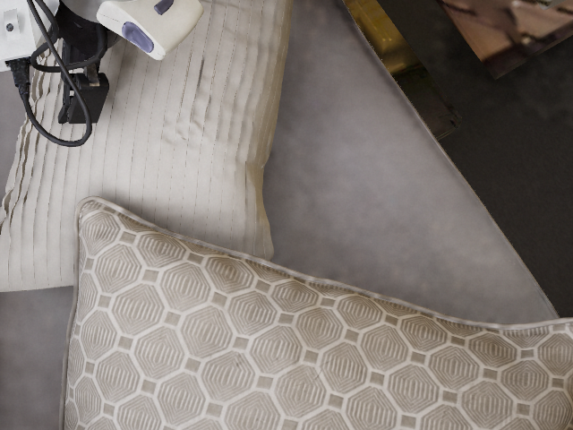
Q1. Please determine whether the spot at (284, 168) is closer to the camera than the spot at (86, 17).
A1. no

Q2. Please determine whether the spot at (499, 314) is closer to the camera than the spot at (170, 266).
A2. no

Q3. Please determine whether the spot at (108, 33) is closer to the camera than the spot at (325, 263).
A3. yes

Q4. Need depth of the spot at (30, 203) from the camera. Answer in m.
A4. The depth is 1.23 meters.

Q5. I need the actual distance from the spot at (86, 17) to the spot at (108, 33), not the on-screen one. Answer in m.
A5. I'd say 0.04 meters.

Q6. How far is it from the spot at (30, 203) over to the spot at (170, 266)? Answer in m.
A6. They're about 0.17 meters apart.

